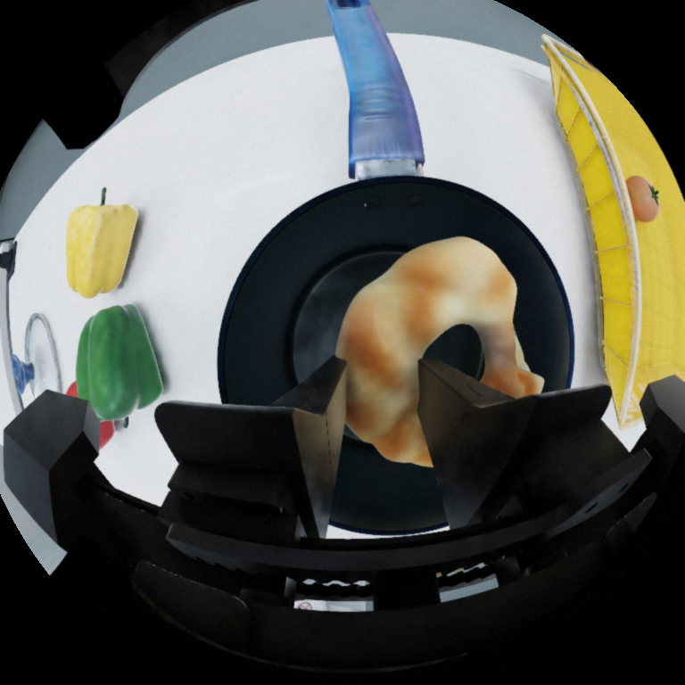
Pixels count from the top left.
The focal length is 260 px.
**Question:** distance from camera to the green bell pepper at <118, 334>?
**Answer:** 144 mm

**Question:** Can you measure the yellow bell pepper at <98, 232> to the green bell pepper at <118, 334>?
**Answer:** 89 mm

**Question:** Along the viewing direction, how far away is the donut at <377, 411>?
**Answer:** 94 mm

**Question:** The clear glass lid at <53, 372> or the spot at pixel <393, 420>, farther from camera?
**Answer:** the clear glass lid at <53, 372>

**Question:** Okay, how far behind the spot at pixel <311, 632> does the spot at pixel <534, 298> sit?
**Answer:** 100 mm

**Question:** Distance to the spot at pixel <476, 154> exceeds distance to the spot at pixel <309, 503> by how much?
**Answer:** 113 mm

